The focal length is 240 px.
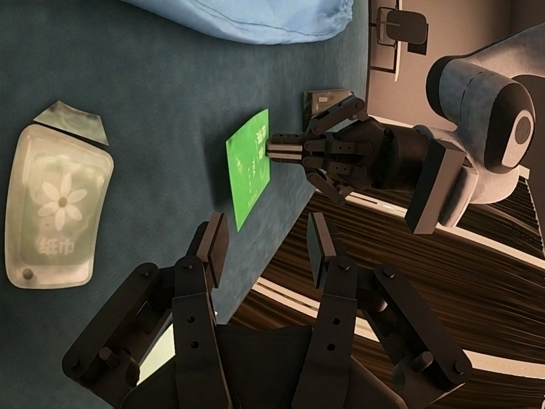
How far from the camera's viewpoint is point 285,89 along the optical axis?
26.5cm

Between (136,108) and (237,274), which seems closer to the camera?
(136,108)

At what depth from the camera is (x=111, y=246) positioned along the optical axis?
12.9 cm

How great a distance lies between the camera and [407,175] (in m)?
0.21

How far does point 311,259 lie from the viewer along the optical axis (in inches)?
4.85

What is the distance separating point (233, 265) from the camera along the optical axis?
0.914ft

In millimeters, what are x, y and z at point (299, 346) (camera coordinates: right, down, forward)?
(8, 43, 63)

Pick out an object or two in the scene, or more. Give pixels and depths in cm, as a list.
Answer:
- green packet [251, 172]: 21.4 cm

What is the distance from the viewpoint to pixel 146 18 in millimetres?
97

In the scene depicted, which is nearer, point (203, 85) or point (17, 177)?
point (17, 177)

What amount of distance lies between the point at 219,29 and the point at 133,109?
0.07 meters

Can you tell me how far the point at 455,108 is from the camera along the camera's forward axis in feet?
0.71

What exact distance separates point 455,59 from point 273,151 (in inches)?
11.57

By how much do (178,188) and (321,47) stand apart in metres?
0.32

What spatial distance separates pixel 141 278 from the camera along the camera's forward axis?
0.08m

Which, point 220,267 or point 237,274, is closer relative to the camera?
point 220,267

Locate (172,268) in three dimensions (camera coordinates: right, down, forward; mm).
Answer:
(-43, 28, 96)

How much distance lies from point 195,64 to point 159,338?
0.24 m
